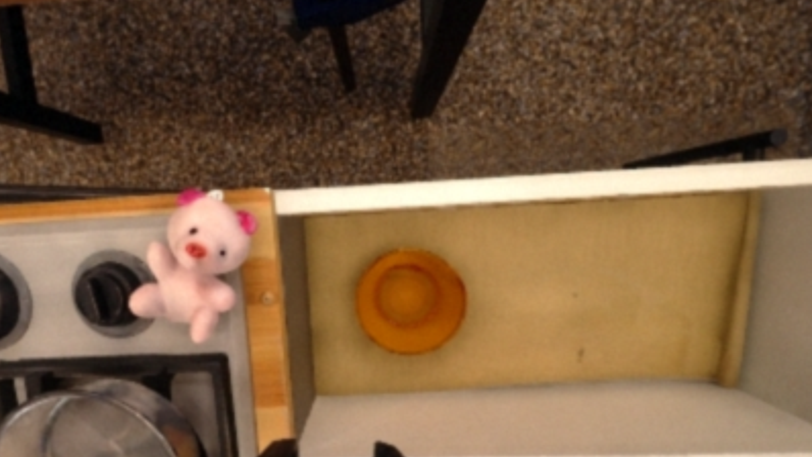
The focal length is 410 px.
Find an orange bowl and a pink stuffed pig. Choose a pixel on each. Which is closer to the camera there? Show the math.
Orange bowl: pixel (413, 321), depth ~ 32.2 cm
Pink stuffed pig: pixel (194, 294), depth ~ 19.9 cm
Comparison: 19.9 < 32.2
Answer: pink stuffed pig
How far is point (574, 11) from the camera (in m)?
0.671
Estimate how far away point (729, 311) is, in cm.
30.9
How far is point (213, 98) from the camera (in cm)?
73.0
